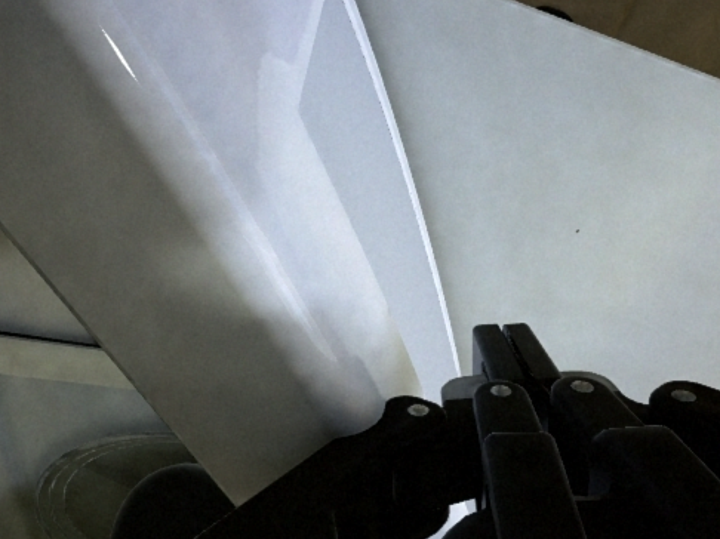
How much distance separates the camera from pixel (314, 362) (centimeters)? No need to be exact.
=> about 10 centimeters
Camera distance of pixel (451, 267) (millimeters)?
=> about 461 millimeters
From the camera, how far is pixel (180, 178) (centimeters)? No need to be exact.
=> about 8 centimeters
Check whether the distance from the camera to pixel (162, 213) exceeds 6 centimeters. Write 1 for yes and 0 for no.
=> 1
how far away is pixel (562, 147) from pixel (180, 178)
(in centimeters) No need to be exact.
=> about 37 centimeters
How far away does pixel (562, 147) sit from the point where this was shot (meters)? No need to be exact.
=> about 0.40 meters
